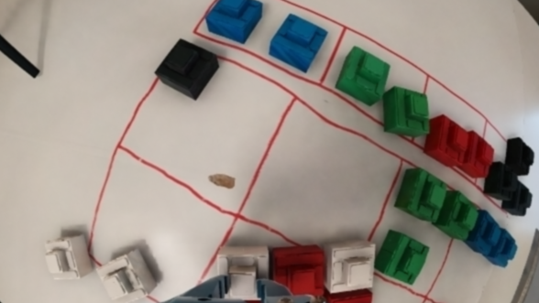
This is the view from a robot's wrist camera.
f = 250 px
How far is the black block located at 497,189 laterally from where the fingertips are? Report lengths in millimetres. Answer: 230 millimetres right
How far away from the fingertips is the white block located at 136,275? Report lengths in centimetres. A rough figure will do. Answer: around 8 centimetres
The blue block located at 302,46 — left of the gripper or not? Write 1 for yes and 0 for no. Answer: 0
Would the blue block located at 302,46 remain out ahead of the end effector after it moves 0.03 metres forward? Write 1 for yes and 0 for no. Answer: 0
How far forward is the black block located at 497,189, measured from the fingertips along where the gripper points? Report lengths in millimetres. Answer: around 14 millimetres
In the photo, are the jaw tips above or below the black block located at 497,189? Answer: below
